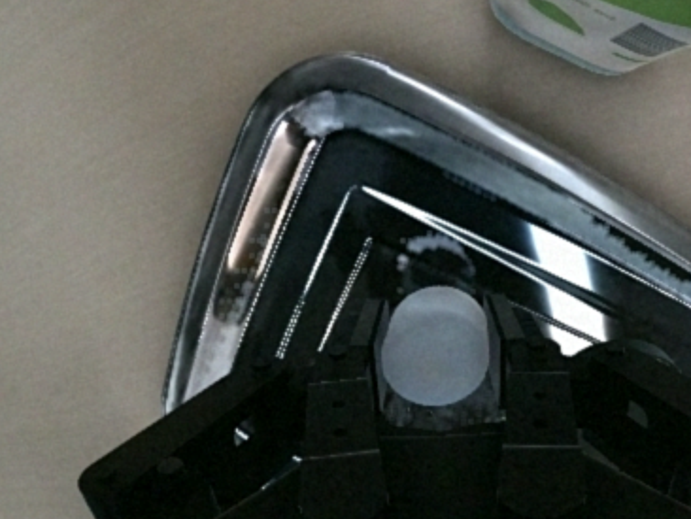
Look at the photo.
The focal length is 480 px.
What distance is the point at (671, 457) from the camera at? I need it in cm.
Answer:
7.4 centimeters.
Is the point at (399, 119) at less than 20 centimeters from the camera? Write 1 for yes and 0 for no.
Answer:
1
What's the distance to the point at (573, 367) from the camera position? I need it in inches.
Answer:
4.1 inches.
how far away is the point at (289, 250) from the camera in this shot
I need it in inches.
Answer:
7.0 inches.
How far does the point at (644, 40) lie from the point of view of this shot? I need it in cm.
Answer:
9.2 centimeters.
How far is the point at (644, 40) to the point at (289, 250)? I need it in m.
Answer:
0.135 meters.
